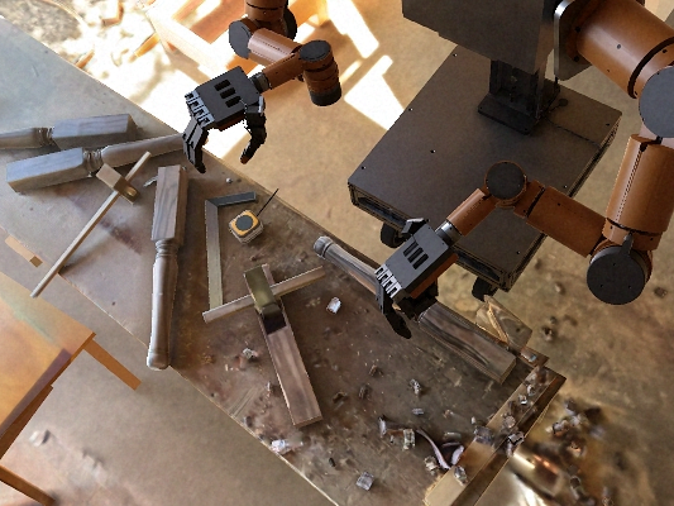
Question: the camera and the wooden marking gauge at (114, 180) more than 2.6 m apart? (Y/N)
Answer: N.

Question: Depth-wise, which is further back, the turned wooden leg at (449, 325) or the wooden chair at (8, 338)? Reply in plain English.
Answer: The wooden chair.

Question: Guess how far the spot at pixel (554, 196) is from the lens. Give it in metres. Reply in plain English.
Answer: Around 1.49 m.

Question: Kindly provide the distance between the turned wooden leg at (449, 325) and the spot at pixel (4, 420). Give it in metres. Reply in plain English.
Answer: They're about 1.19 m apart.

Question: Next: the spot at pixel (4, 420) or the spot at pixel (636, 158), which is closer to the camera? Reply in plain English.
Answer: That's the spot at pixel (636, 158).

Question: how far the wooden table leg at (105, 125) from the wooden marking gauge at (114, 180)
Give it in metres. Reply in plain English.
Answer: That's roughly 0.22 m.

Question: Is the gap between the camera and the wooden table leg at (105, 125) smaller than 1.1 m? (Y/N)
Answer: N.

